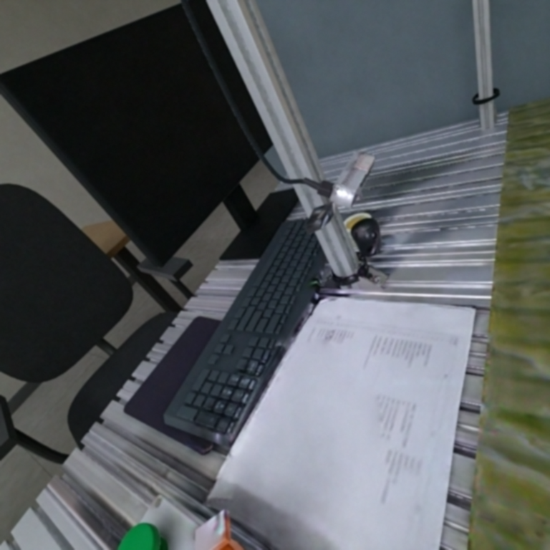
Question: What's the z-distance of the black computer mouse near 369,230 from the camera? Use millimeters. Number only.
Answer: 487

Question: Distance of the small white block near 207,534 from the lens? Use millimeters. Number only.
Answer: 249

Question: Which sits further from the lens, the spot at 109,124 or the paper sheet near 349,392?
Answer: spot at 109,124

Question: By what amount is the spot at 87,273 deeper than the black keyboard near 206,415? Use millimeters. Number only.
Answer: 688

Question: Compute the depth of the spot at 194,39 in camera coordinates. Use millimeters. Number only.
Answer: 633

